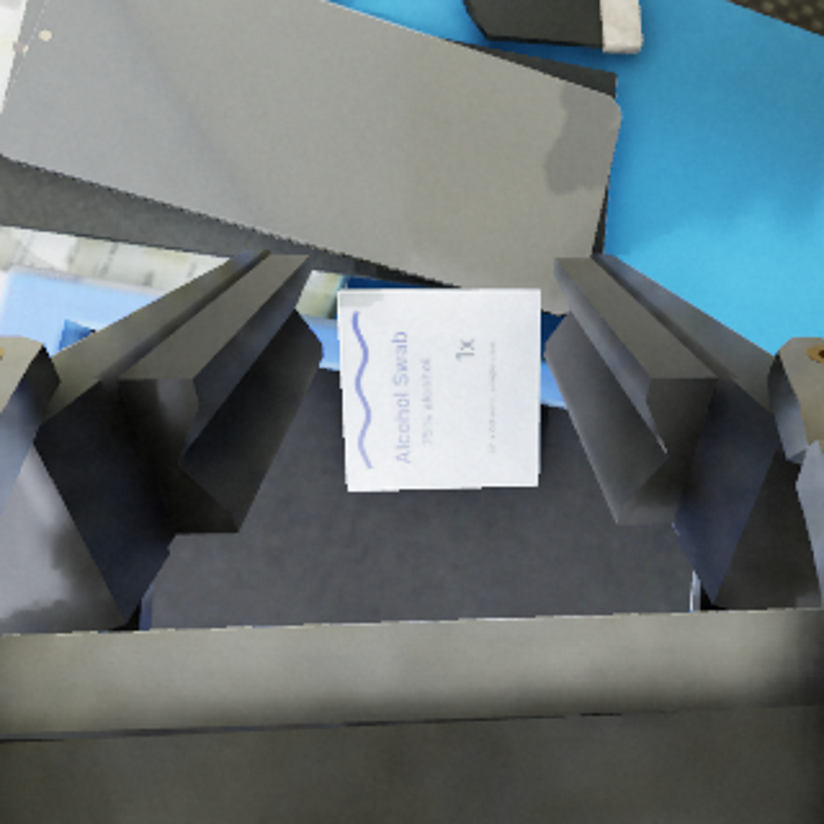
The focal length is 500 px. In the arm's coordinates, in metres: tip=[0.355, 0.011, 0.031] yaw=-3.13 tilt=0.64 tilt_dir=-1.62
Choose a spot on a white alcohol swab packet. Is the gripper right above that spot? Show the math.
White alcohol swab packet: pixel (464, 384)
Going straight down, the gripper lands at: (432, 330)
Gap right in the picture ≈ 0.009 m
Gap up in the picture ≈ -0.014 m
Picture right, in the arm's axes = (cos(yaw), sin(yaw)) = (cos(-3.13), sin(-3.13)) = (-1.000, -0.012)
Picture up, in the arm's axes = (-sin(yaw), cos(yaw)) = (0.012, -1.000)
Move = gap right × picture right + gap up × picture up = 0.009 × (-1.000, -0.012) + (-0.014) × (0.012, -1.000) = (-0.009, 0.014) m
Target = tip + move = (0.355, 0.011) + (-0.009, 0.014) = (0.346, 0.025) m
Length of the move = √((-0.009)² + 0.014²) = 0.017 m
Lined up (within 0.02 m)? 0.017 < 0.02, so yes
